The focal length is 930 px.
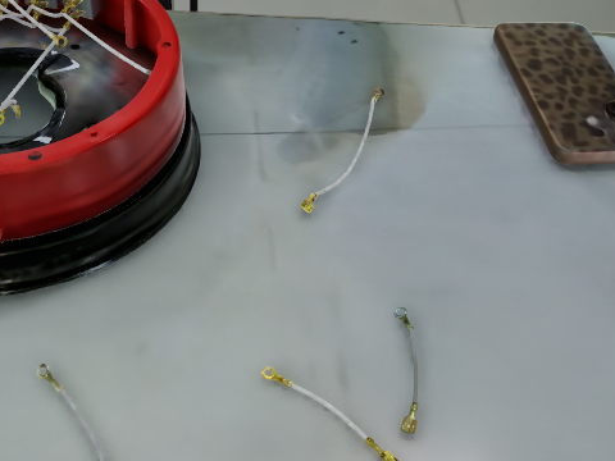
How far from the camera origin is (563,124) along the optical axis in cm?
60.7

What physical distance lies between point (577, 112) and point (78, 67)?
326mm

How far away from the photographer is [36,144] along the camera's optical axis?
519 millimetres

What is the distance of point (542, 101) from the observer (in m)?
0.623

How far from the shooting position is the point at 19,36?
58.9 centimetres

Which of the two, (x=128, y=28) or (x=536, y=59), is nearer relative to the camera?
(x=128, y=28)

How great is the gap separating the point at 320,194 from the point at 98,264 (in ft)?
0.451

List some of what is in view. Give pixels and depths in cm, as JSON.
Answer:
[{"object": "phone", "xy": [578, 117], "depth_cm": 61.5}, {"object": "white wire", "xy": [288, 382], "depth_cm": 45.5}, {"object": "grey-white wire", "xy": [409, 419], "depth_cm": 44.6}]

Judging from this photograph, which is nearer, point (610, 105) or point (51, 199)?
point (51, 199)

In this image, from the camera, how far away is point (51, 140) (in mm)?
522

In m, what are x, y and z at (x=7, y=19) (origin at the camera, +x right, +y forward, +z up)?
(-0.194, 0.602, 0.136)

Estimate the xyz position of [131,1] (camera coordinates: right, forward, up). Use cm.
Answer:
(-10.8, 56.8, 14.0)

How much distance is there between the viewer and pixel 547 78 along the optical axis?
643 mm

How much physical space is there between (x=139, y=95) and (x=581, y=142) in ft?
0.938

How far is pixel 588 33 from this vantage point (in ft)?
2.261

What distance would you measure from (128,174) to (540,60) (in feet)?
1.060

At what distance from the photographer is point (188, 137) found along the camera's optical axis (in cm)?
54.3

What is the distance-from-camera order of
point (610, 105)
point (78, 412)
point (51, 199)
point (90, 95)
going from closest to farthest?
point (78, 412), point (51, 199), point (90, 95), point (610, 105)
